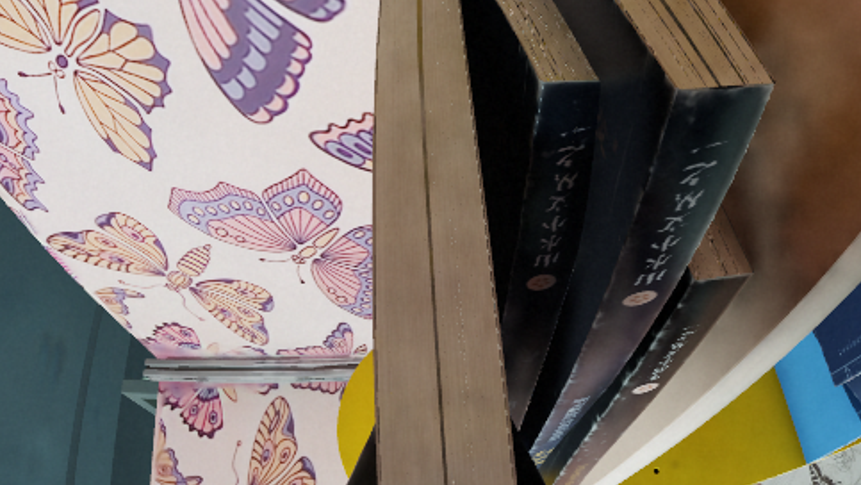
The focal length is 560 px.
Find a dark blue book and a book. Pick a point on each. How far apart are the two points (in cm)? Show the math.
Dark blue book: at (672, 125), depth ~ 5.2 cm
Book: at (441, 295), depth ~ 5.3 cm
Gap across the image ~ 2.8 cm
Depth gap = 5.3 - 5.2 = 0.1 cm
Distance = sqrt(gap across the image**2 + depth gap**2) = sqrt(2.8**2 + 0.1**2) = 2.8 cm
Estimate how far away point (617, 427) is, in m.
0.128
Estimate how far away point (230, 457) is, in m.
0.755
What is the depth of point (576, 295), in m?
0.097
